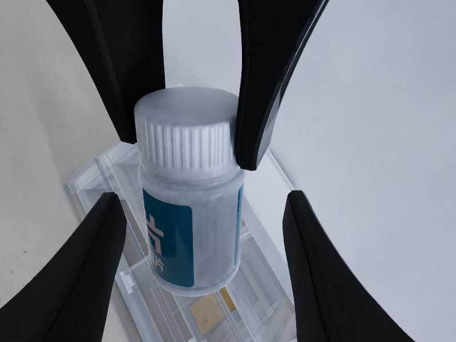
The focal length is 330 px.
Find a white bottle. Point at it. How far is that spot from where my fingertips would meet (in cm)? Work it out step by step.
Where the fingertips would meet: pixel (203, 205), depth ≈ 13.3 cm
White bottle: pixel (183, 236), depth ≈ 10.6 cm
Ahead = object depth - fingertip depth = 10.6 - 13.3 = -2.7 cm
Right of the fingertips ≈ -0.4 cm
Down from the fingertips ≈ 0.5 cm
Total distance = sqrt(ahead^2 + right^2 + down^2) = sqrt((-2.7)^2 + (-0.4)^2 + 0.5^2) = 2.8 cm
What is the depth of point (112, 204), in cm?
12.2
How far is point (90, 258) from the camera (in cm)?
10.4
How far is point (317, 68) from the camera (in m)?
0.589
